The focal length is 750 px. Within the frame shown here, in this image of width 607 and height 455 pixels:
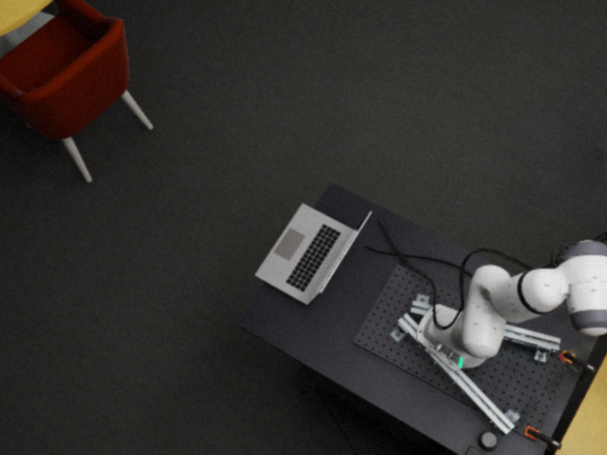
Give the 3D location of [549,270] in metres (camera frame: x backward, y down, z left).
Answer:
(-1.762, 0.099, -0.573)

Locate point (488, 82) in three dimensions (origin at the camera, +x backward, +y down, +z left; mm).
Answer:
(-3660, -702, -895)

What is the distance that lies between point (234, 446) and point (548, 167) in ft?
6.095

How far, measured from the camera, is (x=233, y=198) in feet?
11.340

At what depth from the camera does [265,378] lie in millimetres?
3100

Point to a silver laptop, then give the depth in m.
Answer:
[299,246], 2.520 m

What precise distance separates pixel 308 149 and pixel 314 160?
0.230ft

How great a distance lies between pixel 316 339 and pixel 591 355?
133.2cm

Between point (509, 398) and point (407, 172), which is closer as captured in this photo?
point (509, 398)

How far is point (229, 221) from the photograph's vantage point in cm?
340.8

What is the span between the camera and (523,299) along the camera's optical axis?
5.816ft

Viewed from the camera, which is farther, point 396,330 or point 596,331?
point 396,330

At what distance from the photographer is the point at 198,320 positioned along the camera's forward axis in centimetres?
321.7

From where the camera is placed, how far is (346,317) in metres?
2.425

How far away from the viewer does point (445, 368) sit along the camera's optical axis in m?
2.289

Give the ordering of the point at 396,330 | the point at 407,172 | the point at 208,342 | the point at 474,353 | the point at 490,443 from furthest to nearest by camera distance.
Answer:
the point at 407,172 > the point at 208,342 > the point at 396,330 > the point at 490,443 > the point at 474,353

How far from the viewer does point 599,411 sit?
2.266 metres

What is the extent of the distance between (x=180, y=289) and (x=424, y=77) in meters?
1.563
